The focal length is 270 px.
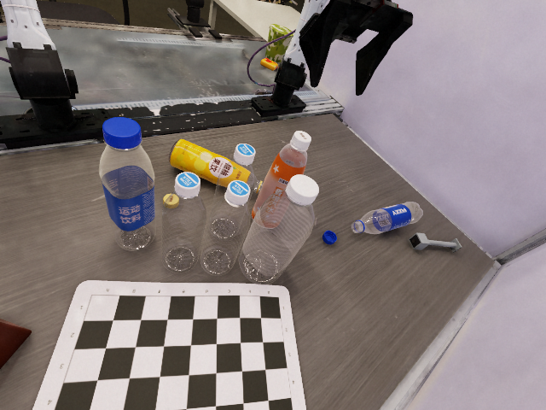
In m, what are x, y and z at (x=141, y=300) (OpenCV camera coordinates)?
(-0.201, 0.145, 0.414)

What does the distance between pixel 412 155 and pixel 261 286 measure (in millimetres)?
734

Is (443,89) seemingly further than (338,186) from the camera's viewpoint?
Yes

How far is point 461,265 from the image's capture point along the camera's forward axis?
2.275ft

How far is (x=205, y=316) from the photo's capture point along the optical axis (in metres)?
0.426

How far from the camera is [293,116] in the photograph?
3.053 feet

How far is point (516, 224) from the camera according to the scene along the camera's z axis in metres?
0.752

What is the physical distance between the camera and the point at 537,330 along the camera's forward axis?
0.391m

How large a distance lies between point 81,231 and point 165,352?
24.9 cm

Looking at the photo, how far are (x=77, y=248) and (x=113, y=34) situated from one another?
82.1cm

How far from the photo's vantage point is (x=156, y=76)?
81.9 centimetres

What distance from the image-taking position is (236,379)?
15.15 inches

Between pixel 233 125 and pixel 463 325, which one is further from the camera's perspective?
pixel 233 125

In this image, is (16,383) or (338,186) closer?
(16,383)

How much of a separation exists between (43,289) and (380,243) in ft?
2.116

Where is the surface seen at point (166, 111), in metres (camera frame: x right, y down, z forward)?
(-0.283, -0.249, 0.721)

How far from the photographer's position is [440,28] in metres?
0.766
